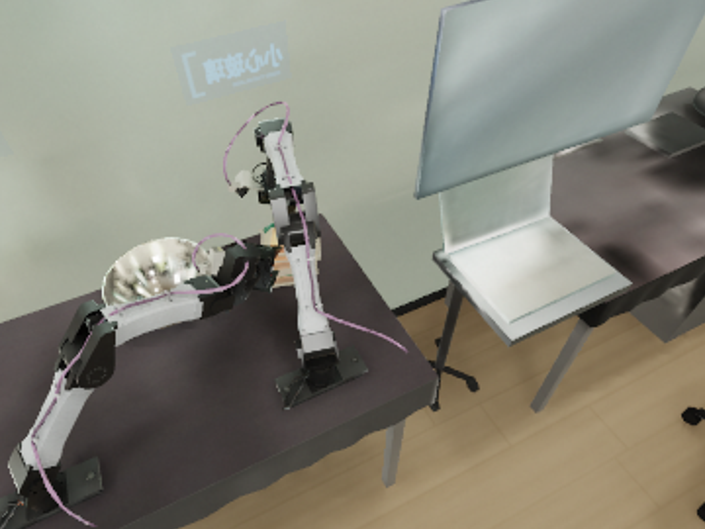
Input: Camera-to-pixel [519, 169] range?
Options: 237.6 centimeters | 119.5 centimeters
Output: 119.5 centimeters
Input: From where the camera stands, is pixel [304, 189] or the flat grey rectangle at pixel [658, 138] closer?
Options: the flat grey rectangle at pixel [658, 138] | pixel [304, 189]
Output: pixel [304, 189]
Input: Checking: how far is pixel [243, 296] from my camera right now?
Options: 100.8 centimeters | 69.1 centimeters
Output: 100.8 centimeters
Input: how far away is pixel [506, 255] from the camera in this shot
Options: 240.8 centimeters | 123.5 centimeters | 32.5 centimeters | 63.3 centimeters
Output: 123.5 centimeters
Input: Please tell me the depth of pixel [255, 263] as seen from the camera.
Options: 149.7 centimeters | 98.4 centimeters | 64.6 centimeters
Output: 98.4 centimeters
